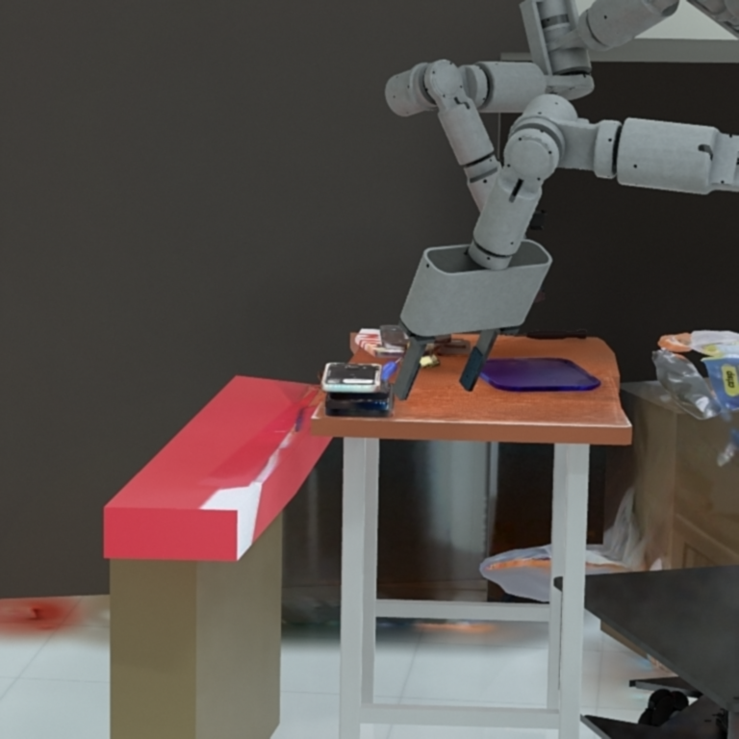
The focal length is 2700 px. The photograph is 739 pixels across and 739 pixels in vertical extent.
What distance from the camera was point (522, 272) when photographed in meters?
2.95

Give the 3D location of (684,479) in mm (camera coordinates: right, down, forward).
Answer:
(479, 168, 4104)

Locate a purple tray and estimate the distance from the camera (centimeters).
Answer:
(552,367), 359.7 centimeters

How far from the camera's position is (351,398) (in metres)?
3.27

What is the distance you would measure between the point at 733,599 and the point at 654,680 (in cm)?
22.0

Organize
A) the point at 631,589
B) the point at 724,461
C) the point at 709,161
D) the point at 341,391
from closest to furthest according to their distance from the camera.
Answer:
the point at 709,161
the point at 341,391
the point at 631,589
the point at 724,461

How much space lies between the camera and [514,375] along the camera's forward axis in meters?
3.53

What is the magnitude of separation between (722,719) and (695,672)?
29.2cm

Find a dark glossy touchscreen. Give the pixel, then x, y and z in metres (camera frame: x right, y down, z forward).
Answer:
(350, 413), at (-0.023, 0.053, 3.266)

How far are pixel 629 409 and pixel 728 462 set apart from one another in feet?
0.67

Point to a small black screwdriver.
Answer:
(549, 335)

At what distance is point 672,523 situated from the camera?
13.503 ft

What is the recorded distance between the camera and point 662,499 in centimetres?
414.3

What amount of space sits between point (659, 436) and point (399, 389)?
120.4cm

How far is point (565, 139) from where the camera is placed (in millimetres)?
2879

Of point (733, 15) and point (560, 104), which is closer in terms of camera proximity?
point (560, 104)

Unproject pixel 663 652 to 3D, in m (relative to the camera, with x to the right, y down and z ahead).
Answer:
(0.357, 0.344, 3.278)

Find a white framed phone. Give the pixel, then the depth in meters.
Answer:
(340, 377), 3.321 meters

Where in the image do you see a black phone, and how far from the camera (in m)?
(381,404), 3.260 m

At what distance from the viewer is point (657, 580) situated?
11.830 feet

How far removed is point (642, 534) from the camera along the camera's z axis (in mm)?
4216

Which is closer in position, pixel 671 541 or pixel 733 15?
pixel 733 15
